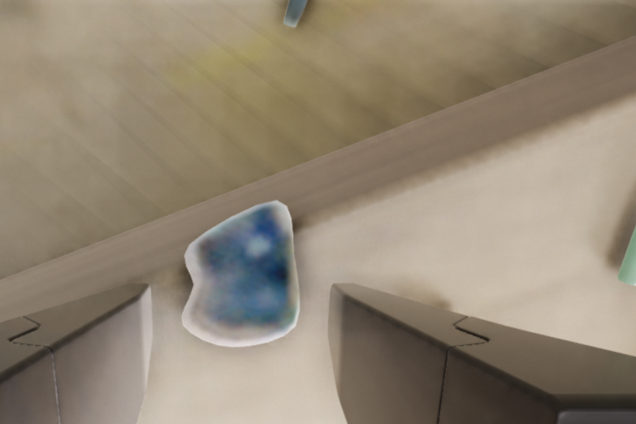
Q1. Q: lateral offset of the spot at column 597, row 188 from the end effector's fingertips.
a: 6.2 centimetres to the left
b: 6.2 centimetres to the right
A1. b

Q2. Tell the distance of the fingers tips to the spot at column 116, row 222.
a: 9.0 centimetres
b: 4.3 centimetres
c: 19.0 centimetres
A2. b

Q3. Along the tool's pointing axis, how far past the tip is the spot at column 597, row 188?
A3. 0.7 centimetres

